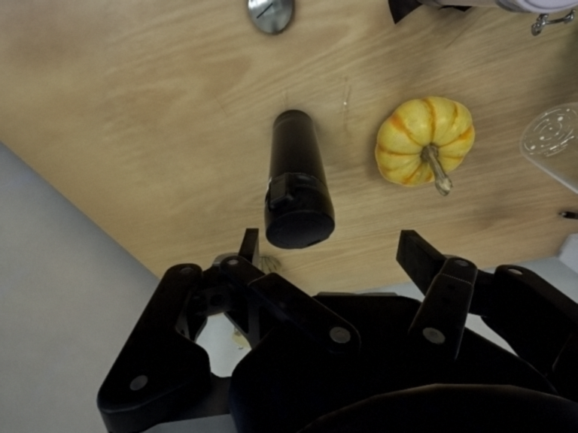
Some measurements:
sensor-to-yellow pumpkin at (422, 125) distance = 31.7 centimeters
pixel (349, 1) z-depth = 29.0 centimeters
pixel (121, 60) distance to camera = 32.6 centimeters
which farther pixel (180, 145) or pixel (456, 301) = pixel (180, 145)
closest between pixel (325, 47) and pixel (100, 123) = pixel (325, 47)
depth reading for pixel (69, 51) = 31.9 centimeters
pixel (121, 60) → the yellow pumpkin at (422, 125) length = 39.0 centimeters
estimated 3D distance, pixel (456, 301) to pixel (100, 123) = 47.6 centimeters
